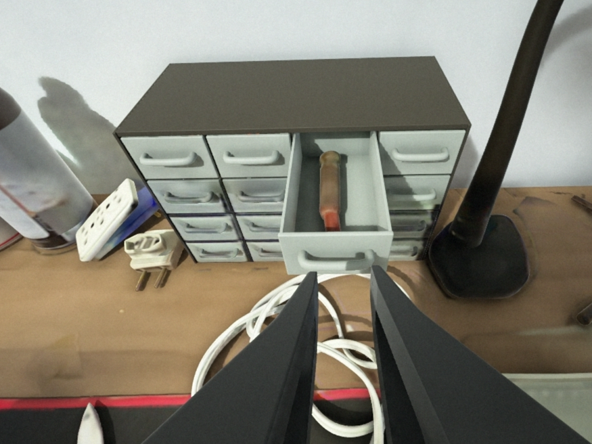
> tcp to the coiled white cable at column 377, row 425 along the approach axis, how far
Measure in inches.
0.9 in along the approach axis.
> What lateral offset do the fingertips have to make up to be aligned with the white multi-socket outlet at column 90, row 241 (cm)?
Looks like 23.5 cm left.
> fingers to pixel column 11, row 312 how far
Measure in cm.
Around 34.0 cm to pixel column 11, row 312.
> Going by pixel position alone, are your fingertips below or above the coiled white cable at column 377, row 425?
The fingertips appear above the coiled white cable at column 377, row 425 in the picture.
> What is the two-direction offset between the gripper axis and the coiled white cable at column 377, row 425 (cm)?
The in-plane displacement from the gripper axis to the coiled white cable at column 377, row 425 amounts to 2.3 cm right and 13.5 cm down.
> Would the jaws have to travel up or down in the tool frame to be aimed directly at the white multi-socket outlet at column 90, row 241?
For pointing at the white multi-socket outlet at column 90, row 241, the required vertical shift in the tool frame is down.
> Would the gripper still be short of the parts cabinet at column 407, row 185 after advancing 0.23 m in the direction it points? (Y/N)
N.
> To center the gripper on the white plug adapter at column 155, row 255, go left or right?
Going by the photo, left.
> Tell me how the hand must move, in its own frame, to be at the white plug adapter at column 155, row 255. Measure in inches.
In the gripper frame, the offset from the fingertips to the white plug adapter at column 155, row 255 is 6.5 in left, 4.0 in down and 5.4 in forward.
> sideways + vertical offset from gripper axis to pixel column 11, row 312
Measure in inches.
Aligning the claw with pixel column 11, row 312 in the gripper's frame takes 11.4 in left and 5.6 in down.
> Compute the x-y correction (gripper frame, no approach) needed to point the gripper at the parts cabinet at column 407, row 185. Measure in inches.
Move the gripper 1.9 in right and 0.7 in down.
